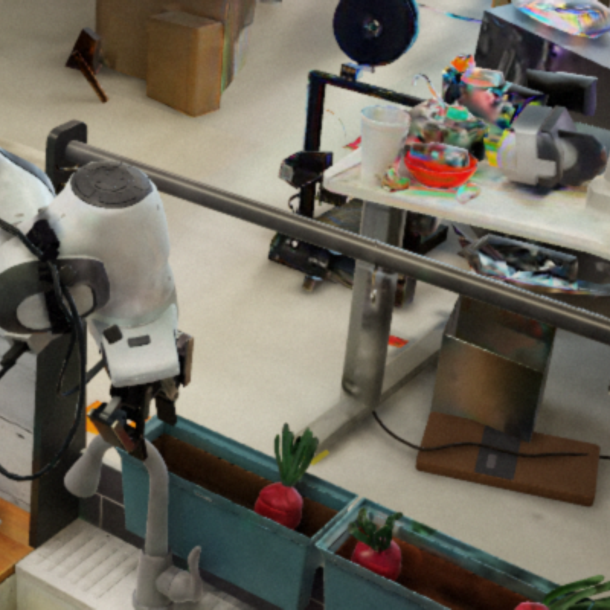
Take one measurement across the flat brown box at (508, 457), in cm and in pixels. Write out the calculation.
Actual size ≈ 34.1 cm
Edges: (421, 440), (597, 476)
Size in the image = sqrt((597 - 421)^2 + (476 - 440)^2) = 180 px
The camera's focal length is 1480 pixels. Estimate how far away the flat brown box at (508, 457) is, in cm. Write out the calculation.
Distance from the camera = focal length * actual size / size in the image = 1480 * 34.1 / 180 = 280.4 cm
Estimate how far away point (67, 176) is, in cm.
155.5
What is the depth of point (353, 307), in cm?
296.1
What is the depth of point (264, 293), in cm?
350.6
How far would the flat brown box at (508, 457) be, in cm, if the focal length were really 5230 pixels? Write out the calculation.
Distance from the camera = focal length * actual size / size in the image = 5230 * 34.1 / 180 = 990.8 cm
